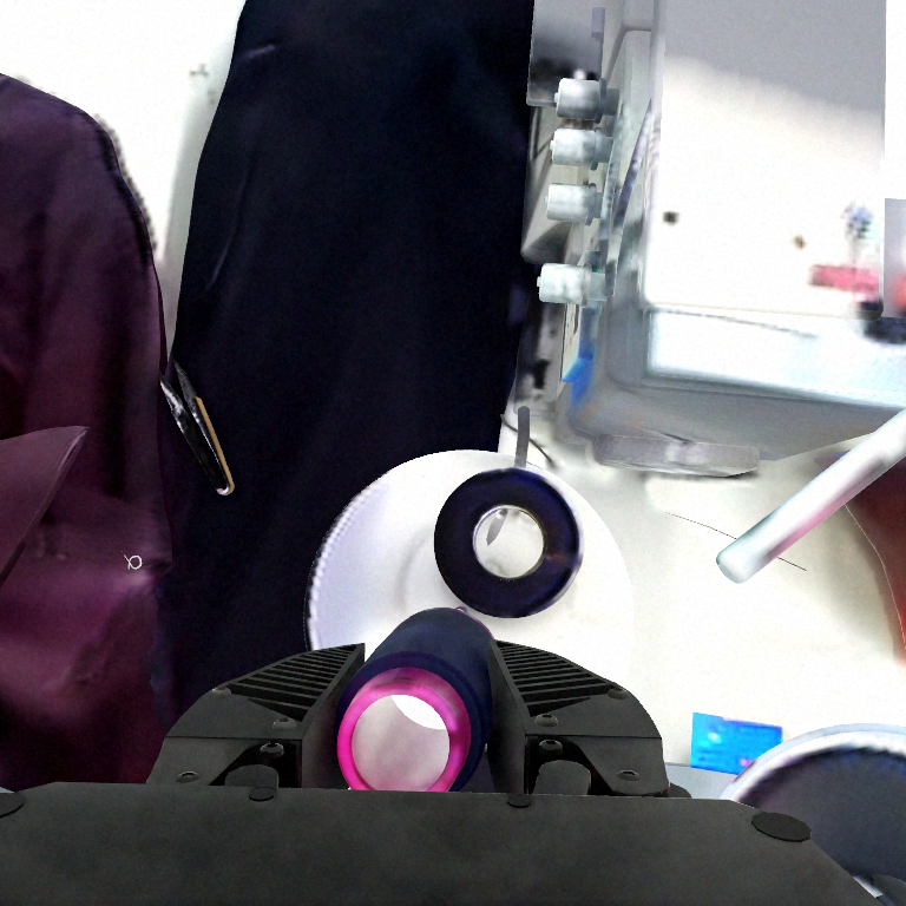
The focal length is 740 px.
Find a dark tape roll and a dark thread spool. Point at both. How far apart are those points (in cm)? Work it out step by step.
Dark tape roll: at (490, 602), depth ≈ 41.9 cm
Dark thread spool: at (382, 754), depth ≈ 16.4 cm
Gap in the image plane ≈ 4.0 cm
Depth gap = 41.9 - 16.4 = 25.5 cm
Straight-line distance = sqrt(gap in the image plane^2 + depth gap^2) = sqrt(4.0^2 + 25.5^2) = 25.8 cm
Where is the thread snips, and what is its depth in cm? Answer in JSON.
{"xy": [194, 441], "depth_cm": 53.6}
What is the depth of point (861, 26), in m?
0.371
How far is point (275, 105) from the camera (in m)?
0.575
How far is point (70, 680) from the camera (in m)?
0.501
